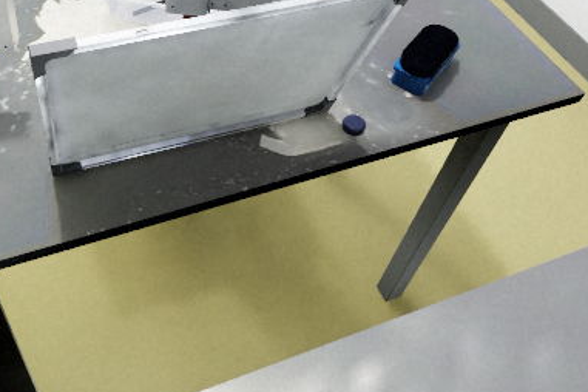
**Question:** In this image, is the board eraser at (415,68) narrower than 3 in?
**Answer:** Yes

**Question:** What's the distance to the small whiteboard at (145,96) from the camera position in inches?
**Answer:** 28.8 in

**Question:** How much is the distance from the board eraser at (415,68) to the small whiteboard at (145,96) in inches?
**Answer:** 17.0 in

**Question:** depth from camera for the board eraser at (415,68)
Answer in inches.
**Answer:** 37.1 in

